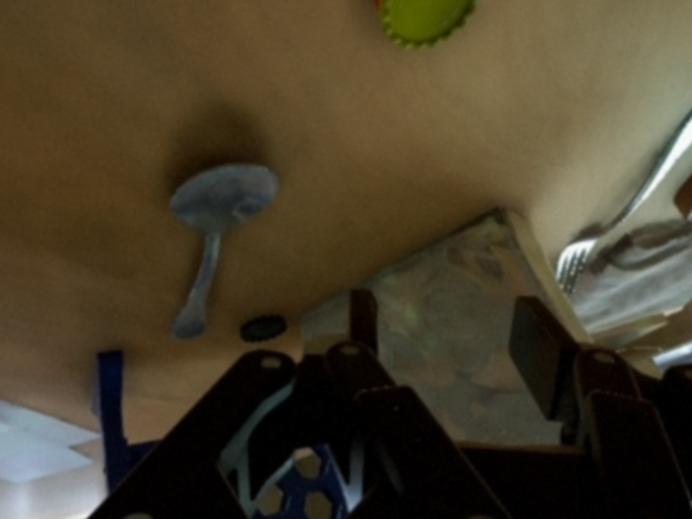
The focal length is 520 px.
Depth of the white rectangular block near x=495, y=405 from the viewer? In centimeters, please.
27.4 centimeters from the camera.

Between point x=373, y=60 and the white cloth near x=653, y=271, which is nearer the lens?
The closer one is point x=373, y=60.

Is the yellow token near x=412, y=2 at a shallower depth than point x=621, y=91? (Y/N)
Y

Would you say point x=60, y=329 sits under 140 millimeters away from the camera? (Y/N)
N

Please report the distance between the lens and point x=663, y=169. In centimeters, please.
Looks like 31.1 centimeters.

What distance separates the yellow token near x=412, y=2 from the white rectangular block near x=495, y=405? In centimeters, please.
About 20.4 centimeters apart.

